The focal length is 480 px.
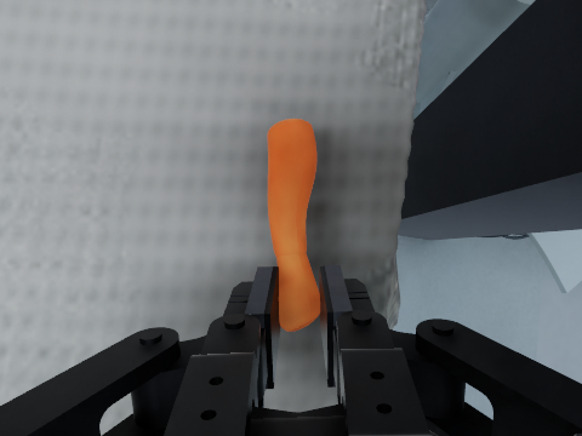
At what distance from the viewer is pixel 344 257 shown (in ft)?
0.645

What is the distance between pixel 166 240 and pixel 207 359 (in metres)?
0.111

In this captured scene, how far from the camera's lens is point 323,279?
0.466 ft

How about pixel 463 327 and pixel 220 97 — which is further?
pixel 220 97

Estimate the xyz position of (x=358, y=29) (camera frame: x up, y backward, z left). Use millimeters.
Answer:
(81, -203, -29)

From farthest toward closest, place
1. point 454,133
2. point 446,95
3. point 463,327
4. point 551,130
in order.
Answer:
1. point 446,95
2. point 454,133
3. point 551,130
4. point 463,327

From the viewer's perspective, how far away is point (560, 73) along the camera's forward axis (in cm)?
28.6

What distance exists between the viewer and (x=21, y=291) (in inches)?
7.59

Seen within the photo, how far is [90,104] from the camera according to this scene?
0.199 metres

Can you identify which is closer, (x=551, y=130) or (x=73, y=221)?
(x=73, y=221)

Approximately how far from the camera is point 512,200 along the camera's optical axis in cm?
36.5

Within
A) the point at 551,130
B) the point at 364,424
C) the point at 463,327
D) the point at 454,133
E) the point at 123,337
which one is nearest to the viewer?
the point at 364,424

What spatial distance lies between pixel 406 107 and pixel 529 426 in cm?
14.6

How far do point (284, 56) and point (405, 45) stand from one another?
0.053 meters

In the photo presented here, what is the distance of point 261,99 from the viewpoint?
0.200m

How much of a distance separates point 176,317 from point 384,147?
0.111m

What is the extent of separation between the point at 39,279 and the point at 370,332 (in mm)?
145

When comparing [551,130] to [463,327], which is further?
[551,130]

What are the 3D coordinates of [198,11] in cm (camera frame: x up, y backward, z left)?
(8.7, -20.2, 3.9)

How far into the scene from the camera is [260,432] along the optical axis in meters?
0.080

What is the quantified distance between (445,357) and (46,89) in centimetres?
18.4

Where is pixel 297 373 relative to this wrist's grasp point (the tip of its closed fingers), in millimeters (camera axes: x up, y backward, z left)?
(-36, -40, 0)

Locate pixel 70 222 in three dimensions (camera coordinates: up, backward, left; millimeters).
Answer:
(-2, -195, 88)

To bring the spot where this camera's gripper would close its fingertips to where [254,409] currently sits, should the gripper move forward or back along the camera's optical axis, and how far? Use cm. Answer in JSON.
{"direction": "back", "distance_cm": 6.6}

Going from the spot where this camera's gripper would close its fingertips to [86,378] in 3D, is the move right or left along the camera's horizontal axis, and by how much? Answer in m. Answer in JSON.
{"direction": "left", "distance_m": 0.043}

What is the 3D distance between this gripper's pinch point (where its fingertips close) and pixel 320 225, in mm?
51

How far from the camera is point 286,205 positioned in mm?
155
